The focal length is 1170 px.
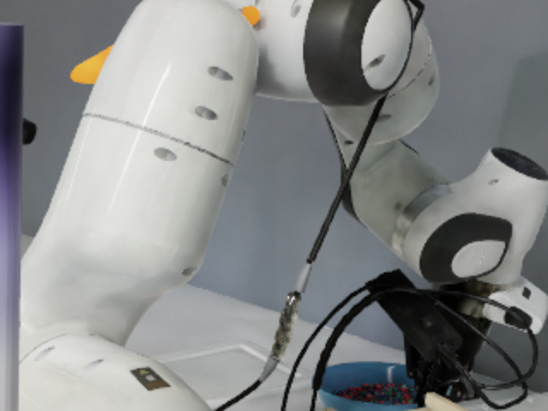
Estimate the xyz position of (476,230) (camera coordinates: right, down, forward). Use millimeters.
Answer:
(202, 25, 1158)

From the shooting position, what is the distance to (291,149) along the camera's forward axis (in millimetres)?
1970

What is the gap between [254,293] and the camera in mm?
2068

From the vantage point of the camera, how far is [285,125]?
197.7cm

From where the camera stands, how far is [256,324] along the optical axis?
1950 mm

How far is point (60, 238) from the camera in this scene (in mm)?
766

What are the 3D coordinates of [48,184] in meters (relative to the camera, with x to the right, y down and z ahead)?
(-0.478, -0.045, 2.492)

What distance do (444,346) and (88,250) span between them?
54.2 centimetres

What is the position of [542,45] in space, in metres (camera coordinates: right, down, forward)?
(0.370, -0.221, 1.610)

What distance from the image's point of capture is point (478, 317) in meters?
1.28

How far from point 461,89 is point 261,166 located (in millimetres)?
445

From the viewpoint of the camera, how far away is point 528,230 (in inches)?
48.00

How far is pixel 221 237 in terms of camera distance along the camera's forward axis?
211.6 centimetres

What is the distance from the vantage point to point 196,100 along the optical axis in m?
0.77

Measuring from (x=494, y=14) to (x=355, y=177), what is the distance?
1.809 feet

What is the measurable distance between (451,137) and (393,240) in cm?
57.2

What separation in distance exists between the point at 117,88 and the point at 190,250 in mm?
118
